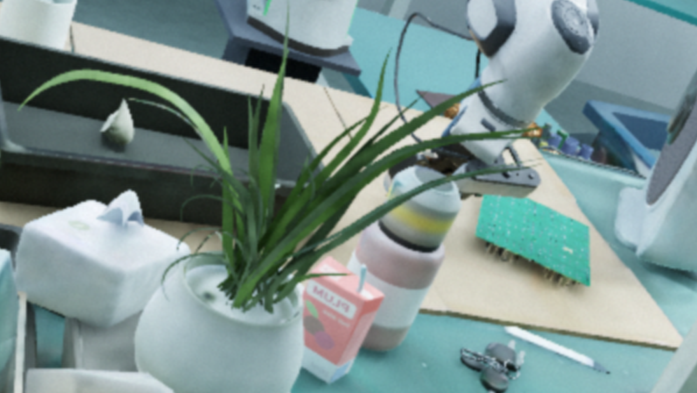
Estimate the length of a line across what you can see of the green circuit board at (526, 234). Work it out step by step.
Physical size ≈ 17.6 cm
Edges: (479, 213), (590, 262)
Size in pixels = √((590 − 479)² + (262 − 213)²) = 121 px
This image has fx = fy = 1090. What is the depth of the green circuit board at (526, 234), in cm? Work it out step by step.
Depth = focal length × physical size ÷ size in pixels = 1090 × 17.6 ÷ 121 = 158.5 cm
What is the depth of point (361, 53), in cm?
238.6
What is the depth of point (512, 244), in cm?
151.2
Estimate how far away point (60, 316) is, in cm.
101.5
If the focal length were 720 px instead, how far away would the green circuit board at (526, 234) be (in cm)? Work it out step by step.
Depth = focal length × physical size ÷ size in pixels = 720 × 17.6 ÷ 121 = 104.7 cm
